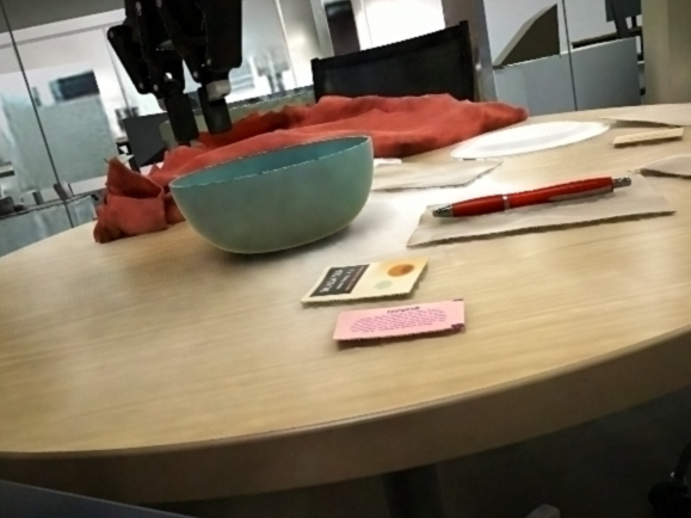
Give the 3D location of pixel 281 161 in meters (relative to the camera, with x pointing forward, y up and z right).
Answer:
(0.575, 0.094, -0.063)

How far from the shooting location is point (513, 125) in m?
0.905

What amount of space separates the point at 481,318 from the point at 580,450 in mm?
1134

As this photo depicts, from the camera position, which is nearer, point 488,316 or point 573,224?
point 488,316

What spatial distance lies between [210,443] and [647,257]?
0.230 metres

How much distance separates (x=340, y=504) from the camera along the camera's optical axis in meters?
1.253

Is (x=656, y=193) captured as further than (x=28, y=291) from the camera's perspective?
No

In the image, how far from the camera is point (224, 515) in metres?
1.302

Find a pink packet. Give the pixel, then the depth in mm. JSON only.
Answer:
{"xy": [374, 324], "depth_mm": 281}

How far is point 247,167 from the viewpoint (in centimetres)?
56.9

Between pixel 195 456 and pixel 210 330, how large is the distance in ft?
0.393

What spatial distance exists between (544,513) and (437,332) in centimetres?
93.3

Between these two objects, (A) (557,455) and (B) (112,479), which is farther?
(A) (557,455)

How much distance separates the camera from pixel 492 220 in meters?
0.415

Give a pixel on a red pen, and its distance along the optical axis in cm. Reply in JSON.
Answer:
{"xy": [548, 192], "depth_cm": 41.7}

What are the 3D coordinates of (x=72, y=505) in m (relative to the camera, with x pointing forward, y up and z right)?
(0.099, -0.041, -0.046)

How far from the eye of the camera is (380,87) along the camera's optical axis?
65.96 inches

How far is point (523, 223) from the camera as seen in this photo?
1.287 feet

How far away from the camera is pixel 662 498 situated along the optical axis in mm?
1014

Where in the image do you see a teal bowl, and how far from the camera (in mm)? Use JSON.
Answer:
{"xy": [307, 187], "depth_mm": 422}
